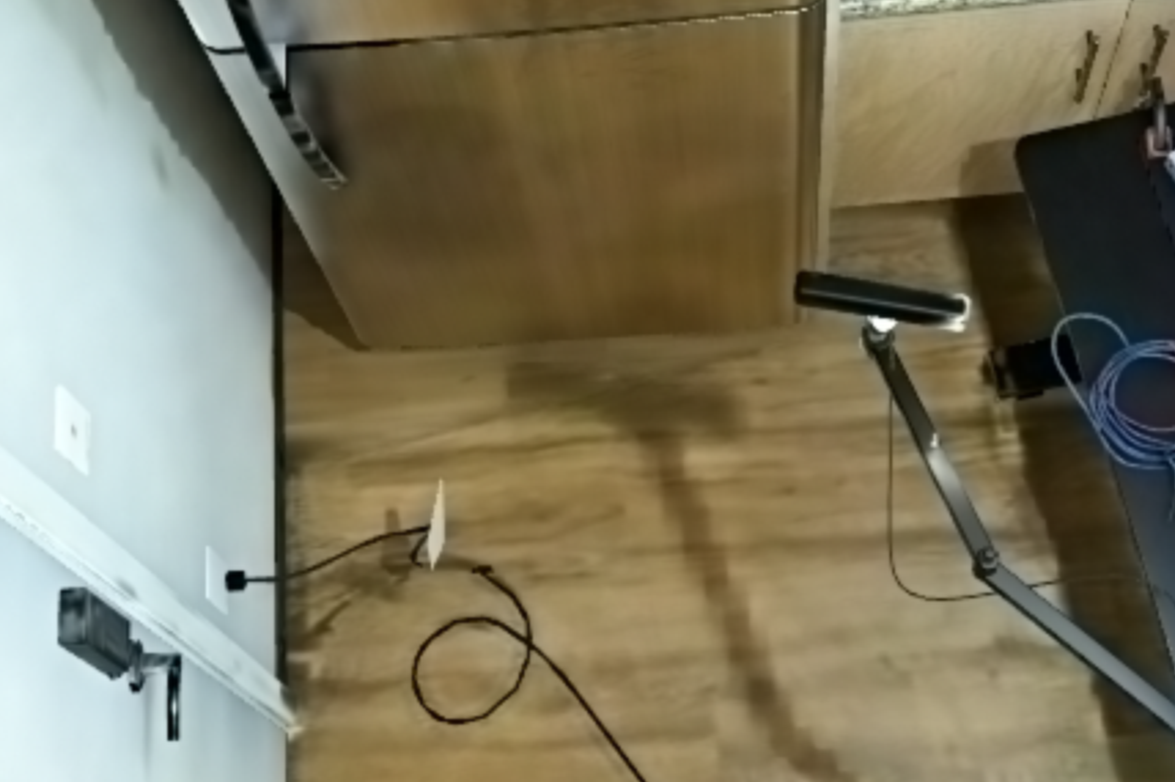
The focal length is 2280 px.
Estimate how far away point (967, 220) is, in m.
3.831
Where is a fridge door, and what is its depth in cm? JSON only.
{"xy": [418, 240], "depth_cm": 332.7}
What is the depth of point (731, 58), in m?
2.781
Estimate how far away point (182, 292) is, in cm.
322.4
